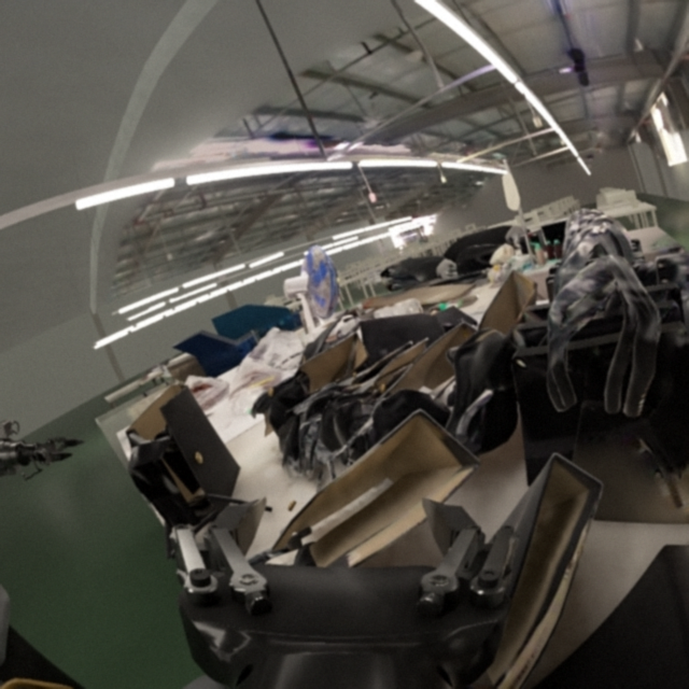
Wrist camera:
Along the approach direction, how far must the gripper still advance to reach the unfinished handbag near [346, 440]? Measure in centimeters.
33.8 cm.
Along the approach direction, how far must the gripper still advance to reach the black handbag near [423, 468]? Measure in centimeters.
19.1 cm.
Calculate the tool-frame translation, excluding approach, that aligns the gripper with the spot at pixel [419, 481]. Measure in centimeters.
8.0 cm to the right and 4.7 cm down.
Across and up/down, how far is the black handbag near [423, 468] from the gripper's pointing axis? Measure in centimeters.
9.1 cm to the right and 4.1 cm down.
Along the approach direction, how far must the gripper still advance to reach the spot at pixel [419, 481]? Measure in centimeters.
16.4 cm.
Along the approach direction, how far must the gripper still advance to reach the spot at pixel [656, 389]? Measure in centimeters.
4.4 cm.
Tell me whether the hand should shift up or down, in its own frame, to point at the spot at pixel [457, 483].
Down.
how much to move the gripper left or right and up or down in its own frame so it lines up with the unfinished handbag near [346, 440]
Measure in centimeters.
0.3 cm to the right and 3.8 cm down.
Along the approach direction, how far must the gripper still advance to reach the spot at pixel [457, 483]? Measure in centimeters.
7.9 cm.
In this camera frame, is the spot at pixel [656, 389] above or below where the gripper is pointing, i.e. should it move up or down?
Up.
